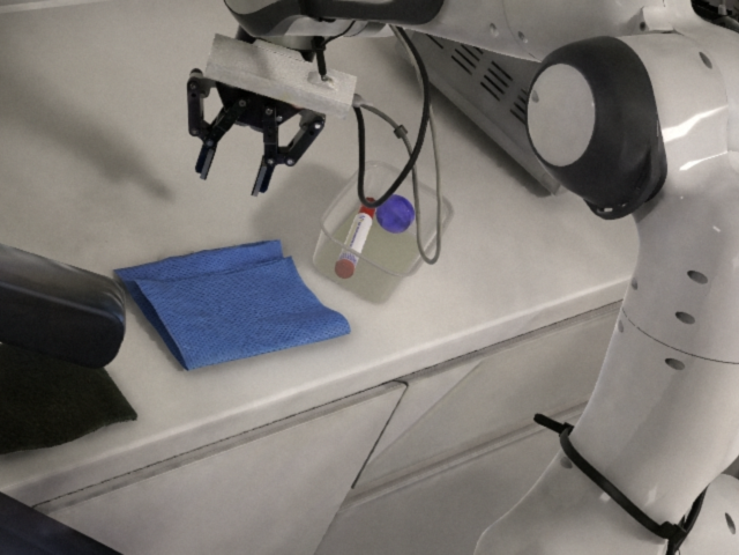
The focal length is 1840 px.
Please identify which of the spot at pixel column 274, row 58 and the spot at pixel column 84, row 124 is nearest the camera. The spot at pixel column 274, row 58.
Work out how far the blue folded cloth near column 246, row 286 is from the camera's viewpoint. 1.75 m.
Please report how much more distance separates the camera from the spot at pixel column 352, row 435 than from the spot at pixel column 694, row 234. 0.64 m.
How far away does the spot at pixel column 261, row 79 sit from the point where this was shot? 1.59 m.
Range to the spot at pixel column 471, row 148? 2.12 m.
What depth does the camera see the spot at pixel column 258, row 476 at? 1.76 m.
What is the Euclidean distance between the blue folded cloth near column 246, row 286 and the spot at pixel column 352, row 435? 0.20 m.
Any idea how far the spot at pixel column 261, row 79 is from the spot at pixel column 274, row 58? 0.03 m.
